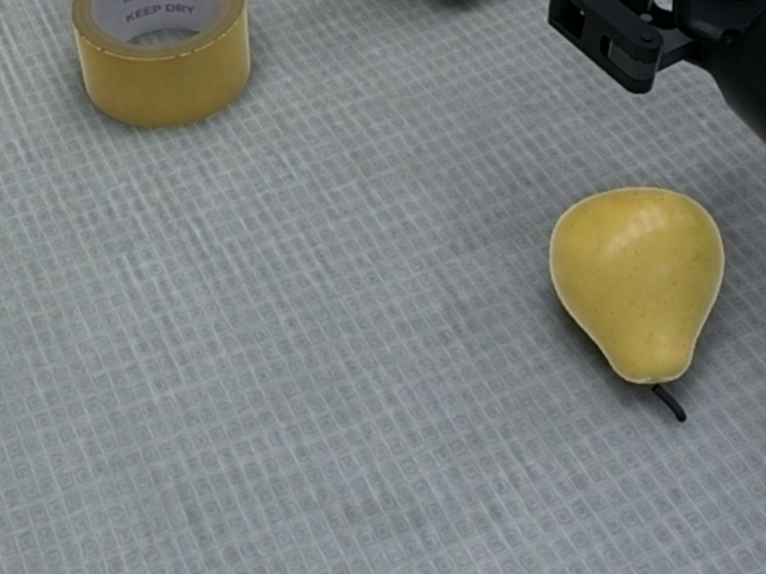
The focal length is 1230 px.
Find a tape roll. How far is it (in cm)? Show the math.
Position in the image: (124, 76)
Opposite edges: (79, 54), (247, 21)
Span in pixels = √((247 - 79)² + (54 - 21)²) = 171 px
Real span ≈ 9.3 cm
Depth = focal length · real span / span in pixels = 1230 · 9.3 / 171 = 66.9 cm
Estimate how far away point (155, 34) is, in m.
0.74
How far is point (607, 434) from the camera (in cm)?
53.8
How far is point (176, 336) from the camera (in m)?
0.59
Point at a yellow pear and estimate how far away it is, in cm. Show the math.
Position in the image: (654, 284)
Opposite edges: (609, 363), (654, 187)
Span in pixels = √((654 - 609)² + (363 - 187)²) = 182 px
Real span ≈ 7.9 cm
Depth = focal length · real span / span in pixels = 1230 · 7.9 / 182 = 53.4 cm
